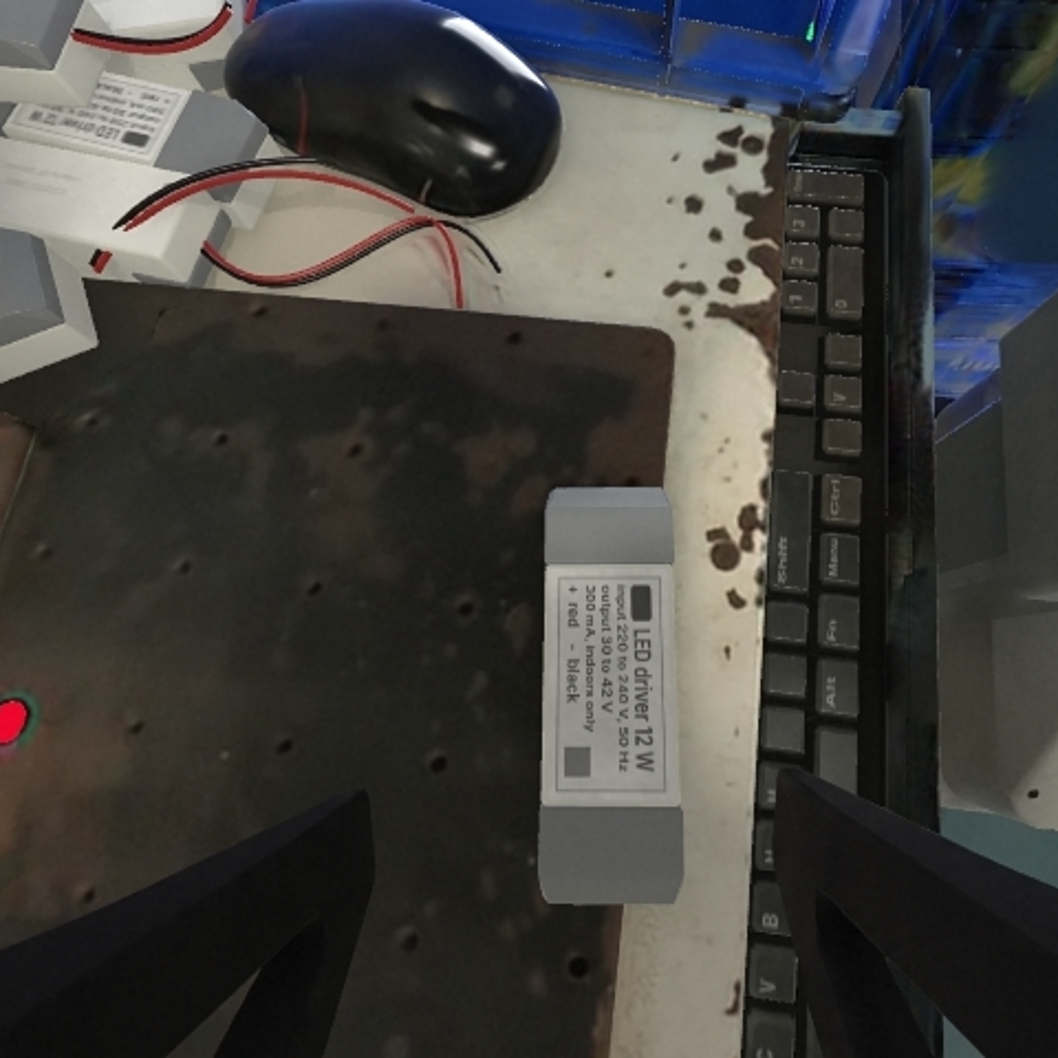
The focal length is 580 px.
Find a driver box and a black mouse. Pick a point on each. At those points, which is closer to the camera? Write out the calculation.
Driver box: at (618, 638), depth: about 13.2 cm
Black mouse: at (364, 71), depth: about 17.5 cm
Depths: 13.2 < 17.5
Answer: driver box
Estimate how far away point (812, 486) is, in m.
0.232
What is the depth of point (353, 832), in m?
0.073
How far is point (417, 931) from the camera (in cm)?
14.0
